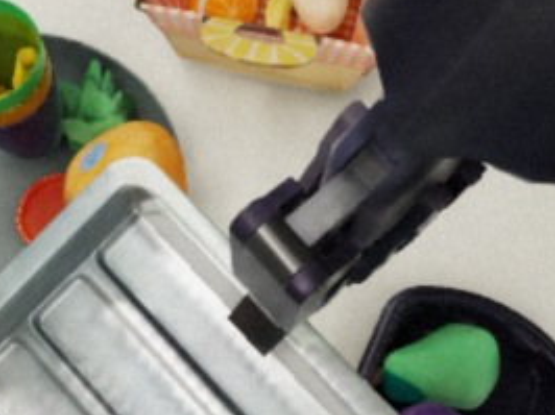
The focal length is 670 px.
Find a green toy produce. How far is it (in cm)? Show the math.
Pixel: (460, 382)
Endpoints: (386, 357), (498, 370)
Span in the image = √((498 − 386)² + (370 − 357)²) = 113 px
True span ≈ 7.7 cm
Distance = focal length × true span / span in the image = 670 × 7.7 / 113 = 45.7 cm
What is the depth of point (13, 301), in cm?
27.4
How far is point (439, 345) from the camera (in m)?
0.47
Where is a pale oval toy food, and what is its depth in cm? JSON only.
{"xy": [316, 1], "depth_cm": 52.3}
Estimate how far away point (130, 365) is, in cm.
27.3
